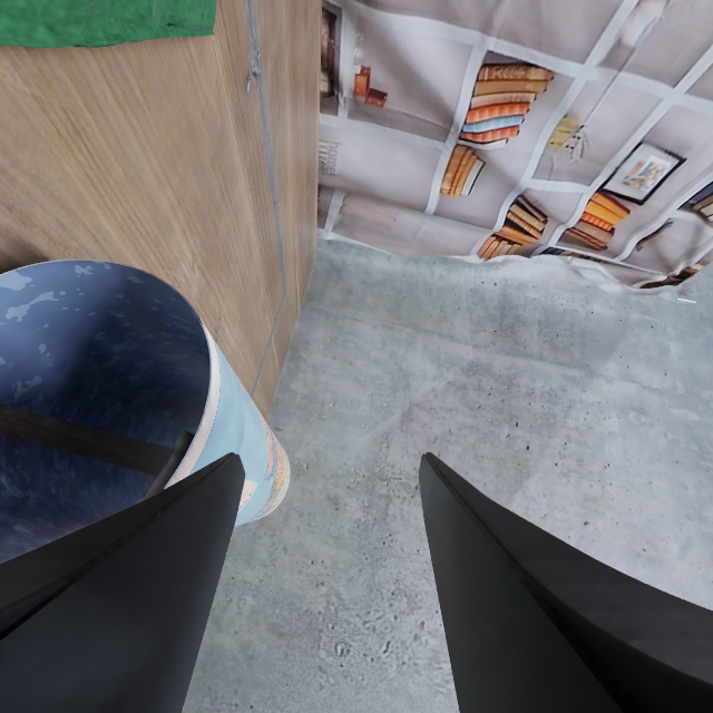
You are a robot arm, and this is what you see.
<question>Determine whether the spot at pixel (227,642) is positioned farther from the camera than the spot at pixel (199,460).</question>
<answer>Yes.</answer>
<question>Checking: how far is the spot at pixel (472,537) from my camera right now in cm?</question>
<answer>The depth of the spot at pixel (472,537) is 7.0 centimetres.</answer>
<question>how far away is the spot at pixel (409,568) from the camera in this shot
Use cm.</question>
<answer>The camera sees the spot at pixel (409,568) at a depth of 82.3 centimetres.</answer>
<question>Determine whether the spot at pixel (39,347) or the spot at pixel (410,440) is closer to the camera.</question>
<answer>Of the spot at pixel (410,440) and the spot at pixel (39,347), the one nearer the lens is the spot at pixel (39,347).</answer>
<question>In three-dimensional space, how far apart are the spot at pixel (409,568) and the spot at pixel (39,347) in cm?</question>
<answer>The segment joining the spot at pixel (409,568) and the spot at pixel (39,347) has a length of 80.6 centimetres.</answer>
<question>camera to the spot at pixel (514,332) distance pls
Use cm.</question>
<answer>The depth of the spot at pixel (514,332) is 105.2 centimetres.</answer>
